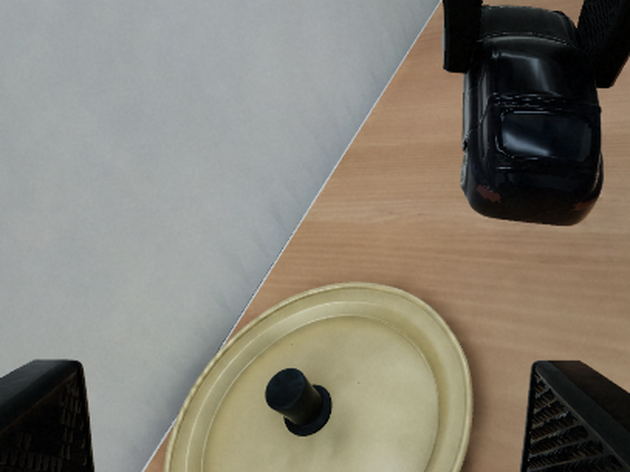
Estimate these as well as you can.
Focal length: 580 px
Q1. Which way to the black toy car from the tool tip, left or right?
A1. Right.

Q2. How far does the arm still need to advance before the fingertips are even with the black toy car?
A2. 2.0 inches.

Q3. whats the distance to the gold pot lid from the gripper fingers
A3. 8.7 inches.

